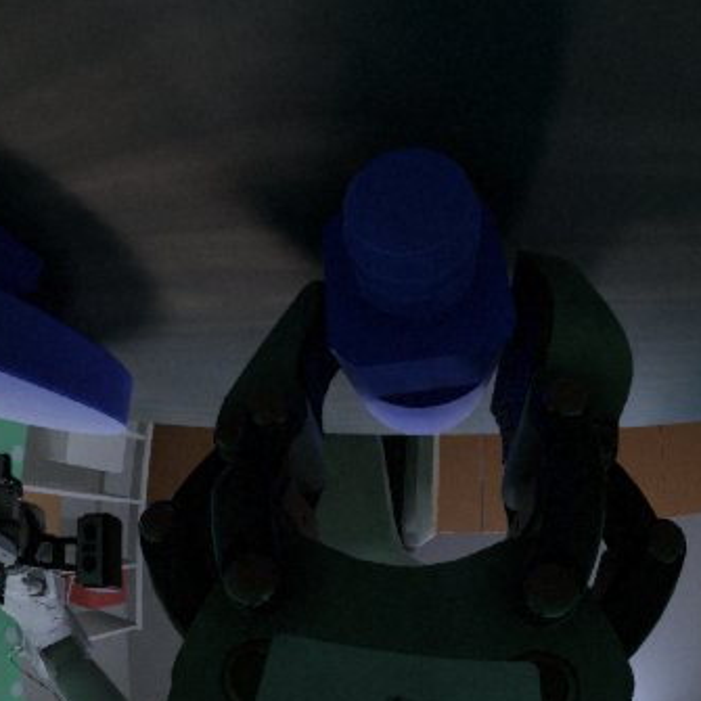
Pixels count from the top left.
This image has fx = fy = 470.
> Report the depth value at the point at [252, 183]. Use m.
It's roughly 0.10 m from the lens.
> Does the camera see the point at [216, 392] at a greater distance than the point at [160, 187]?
Yes
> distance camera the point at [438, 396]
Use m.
Estimated at 0.10 m.
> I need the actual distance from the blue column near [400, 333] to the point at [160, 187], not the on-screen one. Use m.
Roughly 0.07 m in a straight line.
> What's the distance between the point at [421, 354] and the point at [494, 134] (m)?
Estimated: 0.04 m.
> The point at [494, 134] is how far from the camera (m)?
Depth: 0.08 m.
